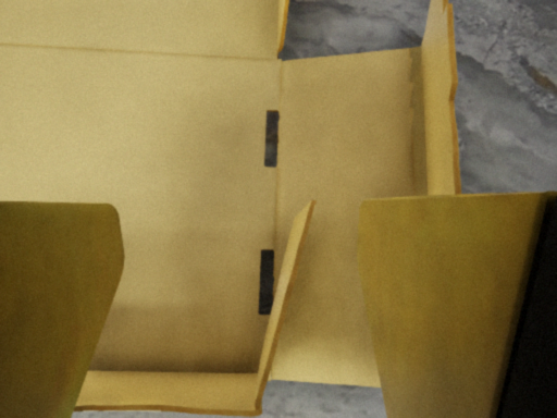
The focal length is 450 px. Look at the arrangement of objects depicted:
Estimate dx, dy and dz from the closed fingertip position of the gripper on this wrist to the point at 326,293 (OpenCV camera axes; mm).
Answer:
(22, 19, 36)

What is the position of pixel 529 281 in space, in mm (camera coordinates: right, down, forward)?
(18, 5, 33)

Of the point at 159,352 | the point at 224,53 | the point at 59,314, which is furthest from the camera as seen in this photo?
the point at 224,53

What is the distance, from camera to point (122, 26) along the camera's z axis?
0.148m

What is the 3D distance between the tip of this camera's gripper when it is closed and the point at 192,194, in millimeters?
50

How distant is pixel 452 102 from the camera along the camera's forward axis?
93 mm

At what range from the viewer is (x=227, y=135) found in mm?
143

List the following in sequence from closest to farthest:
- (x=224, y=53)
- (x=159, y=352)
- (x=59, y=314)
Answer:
(x=59, y=314) < (x=159, y=352) < (x=224, y=53)

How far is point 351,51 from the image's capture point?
15.2 centimetres

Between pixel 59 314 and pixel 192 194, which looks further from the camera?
pixel 192 194

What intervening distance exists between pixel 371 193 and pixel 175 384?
0.074 meters

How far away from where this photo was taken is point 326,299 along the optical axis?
12.8cm

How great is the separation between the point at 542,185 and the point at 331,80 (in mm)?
76

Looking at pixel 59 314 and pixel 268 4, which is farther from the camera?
pixel 268 4

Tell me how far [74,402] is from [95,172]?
0.266ft

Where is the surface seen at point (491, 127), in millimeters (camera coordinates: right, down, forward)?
(70, -27, 149)

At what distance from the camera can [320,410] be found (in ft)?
0.427

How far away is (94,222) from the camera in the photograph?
0.080 meters

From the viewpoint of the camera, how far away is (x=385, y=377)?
0.073m

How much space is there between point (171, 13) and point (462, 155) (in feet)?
0.350

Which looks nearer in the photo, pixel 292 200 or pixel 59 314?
pixel 59 314

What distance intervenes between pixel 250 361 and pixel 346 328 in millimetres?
29

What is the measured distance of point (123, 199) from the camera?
0.137 m

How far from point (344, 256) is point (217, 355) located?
0.046m

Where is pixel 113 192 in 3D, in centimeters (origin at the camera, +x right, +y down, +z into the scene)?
(-5.0, -0.5, 13.7)

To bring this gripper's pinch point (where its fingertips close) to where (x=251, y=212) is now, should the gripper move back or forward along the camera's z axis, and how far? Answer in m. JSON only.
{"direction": "forward", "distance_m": 0.045}

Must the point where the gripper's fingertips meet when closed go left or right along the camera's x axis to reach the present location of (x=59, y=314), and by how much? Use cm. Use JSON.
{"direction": "left", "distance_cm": 2.5}
